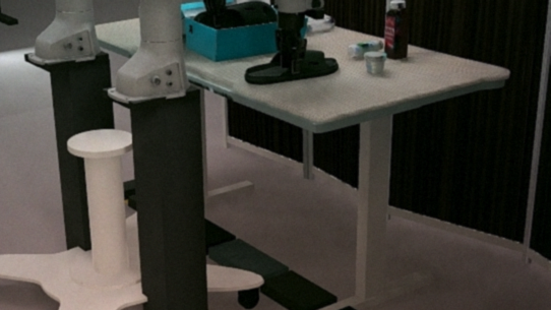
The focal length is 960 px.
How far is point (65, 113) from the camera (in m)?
2.987
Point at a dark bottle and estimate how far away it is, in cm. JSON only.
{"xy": [392, 29], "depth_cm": 282.3}
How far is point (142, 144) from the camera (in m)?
2.619
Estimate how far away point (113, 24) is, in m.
3.403
